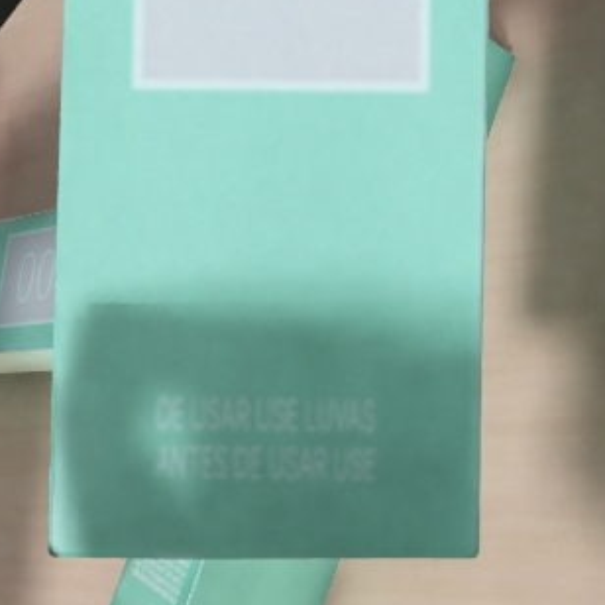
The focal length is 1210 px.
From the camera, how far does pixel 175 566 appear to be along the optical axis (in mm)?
294

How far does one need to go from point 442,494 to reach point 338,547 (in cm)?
1.3

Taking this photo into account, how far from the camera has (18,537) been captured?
0.42 m

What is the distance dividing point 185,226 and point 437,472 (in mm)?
38

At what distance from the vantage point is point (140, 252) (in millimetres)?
133

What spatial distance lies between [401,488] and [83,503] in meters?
0.03

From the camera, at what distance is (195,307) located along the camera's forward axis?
132 mm

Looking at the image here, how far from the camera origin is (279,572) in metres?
0.31

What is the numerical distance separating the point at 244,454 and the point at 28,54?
397 mm

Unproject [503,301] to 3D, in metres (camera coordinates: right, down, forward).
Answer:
(0.051, 0.000, 0.301)

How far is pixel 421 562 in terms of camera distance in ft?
0.99

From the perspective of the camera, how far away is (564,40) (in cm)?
30.7

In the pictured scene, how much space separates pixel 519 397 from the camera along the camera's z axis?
291 millimetres

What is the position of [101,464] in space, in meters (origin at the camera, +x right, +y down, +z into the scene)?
(-0.022, 0.017, 0.133)

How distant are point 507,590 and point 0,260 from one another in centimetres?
21.6

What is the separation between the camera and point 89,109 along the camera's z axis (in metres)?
0.13

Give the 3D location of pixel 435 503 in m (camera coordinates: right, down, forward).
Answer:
(0.014, 0.022, 0.129)

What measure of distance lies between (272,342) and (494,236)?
0.19 metres
